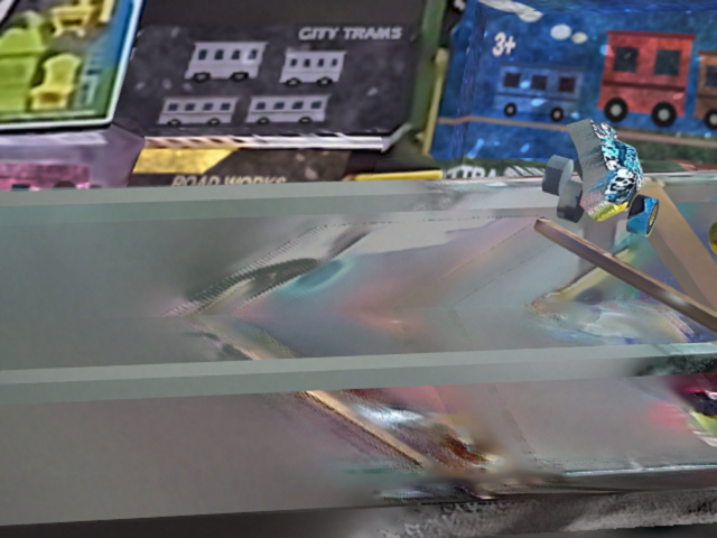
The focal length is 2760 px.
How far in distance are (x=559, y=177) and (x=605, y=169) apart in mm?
79

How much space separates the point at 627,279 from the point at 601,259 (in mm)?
40

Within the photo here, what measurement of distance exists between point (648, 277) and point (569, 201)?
14.7 cm

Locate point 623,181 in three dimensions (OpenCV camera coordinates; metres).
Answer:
(0.280, -0.093, 2.923)

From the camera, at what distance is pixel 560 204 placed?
2.947 meters

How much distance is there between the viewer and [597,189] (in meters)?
2.924

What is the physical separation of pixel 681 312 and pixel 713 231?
0.139 m

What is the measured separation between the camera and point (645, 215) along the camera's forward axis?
2931 mm

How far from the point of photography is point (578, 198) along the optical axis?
2944 millimetres

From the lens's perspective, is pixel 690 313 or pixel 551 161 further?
pixel 551 161

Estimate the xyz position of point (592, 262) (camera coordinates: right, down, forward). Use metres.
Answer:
(0.244, -0.006, 2.891)

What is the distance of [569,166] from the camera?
3009 millimetres

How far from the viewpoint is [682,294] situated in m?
2.822

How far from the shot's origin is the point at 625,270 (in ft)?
9.377

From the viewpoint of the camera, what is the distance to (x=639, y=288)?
2851 millimetres
